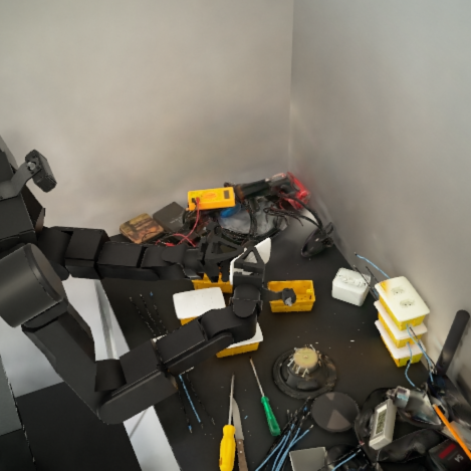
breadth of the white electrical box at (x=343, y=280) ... 0.09 m
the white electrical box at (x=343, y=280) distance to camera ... 2.12 m
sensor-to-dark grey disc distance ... 1.87 m
